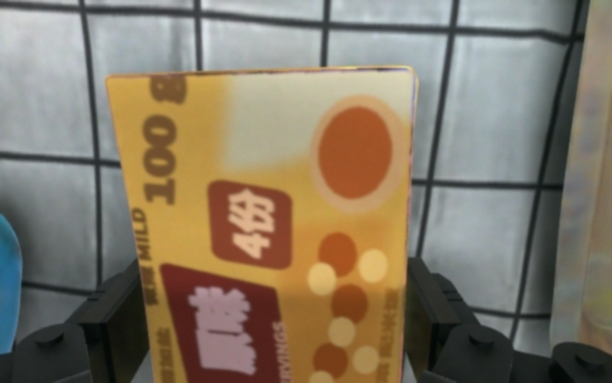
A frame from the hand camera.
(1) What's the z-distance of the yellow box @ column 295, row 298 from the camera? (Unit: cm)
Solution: 10.6 cm.
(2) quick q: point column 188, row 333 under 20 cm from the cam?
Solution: Yep.
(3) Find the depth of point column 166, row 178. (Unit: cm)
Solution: 9.8 cm.
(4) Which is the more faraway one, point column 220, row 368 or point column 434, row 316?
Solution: Point column 220, row 368.
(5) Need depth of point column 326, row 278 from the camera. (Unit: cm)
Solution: 10.4 cm.
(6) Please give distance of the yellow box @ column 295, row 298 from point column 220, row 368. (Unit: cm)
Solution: 3.1 cm.
